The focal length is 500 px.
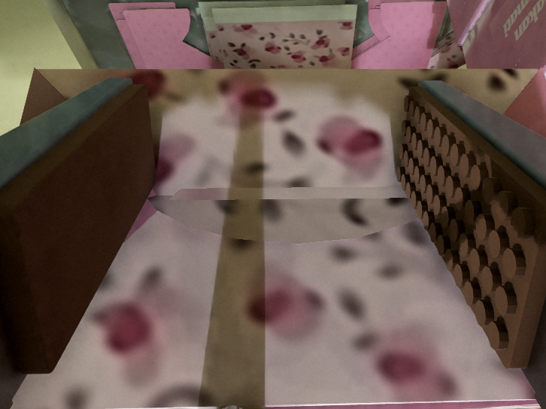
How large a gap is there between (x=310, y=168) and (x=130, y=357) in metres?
0.048

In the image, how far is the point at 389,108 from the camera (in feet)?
0.355

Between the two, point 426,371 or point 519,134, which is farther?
point 426,371

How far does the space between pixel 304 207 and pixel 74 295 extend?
4.9cm

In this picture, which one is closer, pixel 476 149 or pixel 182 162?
pixel 476 149

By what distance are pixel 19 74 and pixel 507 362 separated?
1774 millimetres

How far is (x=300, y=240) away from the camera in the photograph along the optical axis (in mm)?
95

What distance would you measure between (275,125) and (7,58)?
1.662 meters

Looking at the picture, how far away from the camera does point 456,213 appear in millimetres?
71

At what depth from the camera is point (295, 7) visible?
1.258 feet

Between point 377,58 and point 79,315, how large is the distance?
16.34 inches

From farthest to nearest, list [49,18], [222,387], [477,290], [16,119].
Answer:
[16,119] > [49,18] > [222,387] > [477,290]

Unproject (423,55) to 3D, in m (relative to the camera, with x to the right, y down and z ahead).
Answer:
(0.132, -0.131, 0.431)

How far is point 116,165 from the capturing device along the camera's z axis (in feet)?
0.254

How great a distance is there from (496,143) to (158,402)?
0.064 metres

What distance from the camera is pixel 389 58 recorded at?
1.428 ft

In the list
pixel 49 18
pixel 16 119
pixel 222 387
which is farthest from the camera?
pixel 16 119

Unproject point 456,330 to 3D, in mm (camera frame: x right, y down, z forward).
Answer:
(32, 22, 88)

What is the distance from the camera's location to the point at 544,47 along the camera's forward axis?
9.26 inches

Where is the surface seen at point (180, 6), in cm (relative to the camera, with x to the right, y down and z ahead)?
(-7.2, -15.5, 39.0)

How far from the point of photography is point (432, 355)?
0.282ft

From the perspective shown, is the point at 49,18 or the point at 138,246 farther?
the point at 49,18

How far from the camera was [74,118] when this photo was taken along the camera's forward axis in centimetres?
7.0
